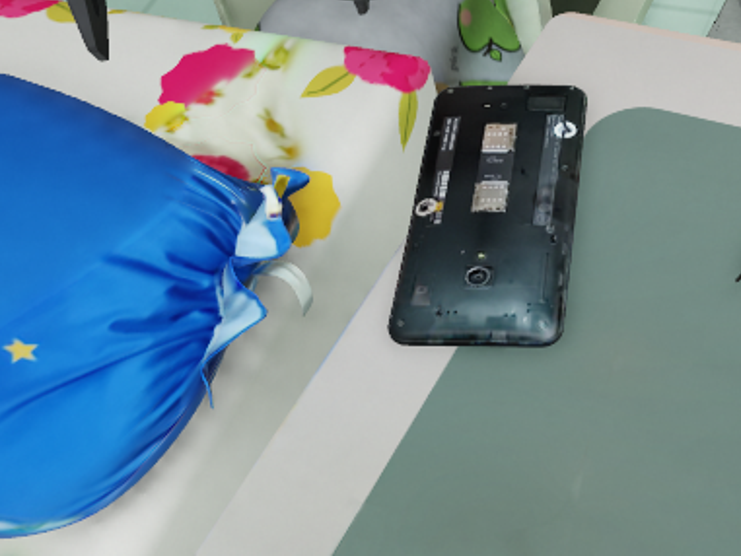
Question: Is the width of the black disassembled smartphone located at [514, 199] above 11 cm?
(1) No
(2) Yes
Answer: 1

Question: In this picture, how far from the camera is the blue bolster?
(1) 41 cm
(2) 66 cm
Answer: 2

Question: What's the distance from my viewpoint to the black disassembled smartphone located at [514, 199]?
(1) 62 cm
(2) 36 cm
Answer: 1

